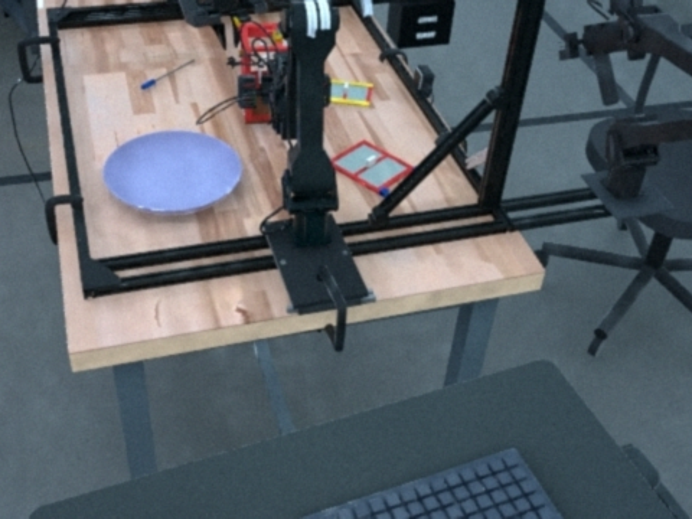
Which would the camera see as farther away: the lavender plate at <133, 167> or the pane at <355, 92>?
the pane
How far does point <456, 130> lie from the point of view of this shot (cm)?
153cm
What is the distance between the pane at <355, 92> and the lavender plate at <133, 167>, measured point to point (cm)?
53cm
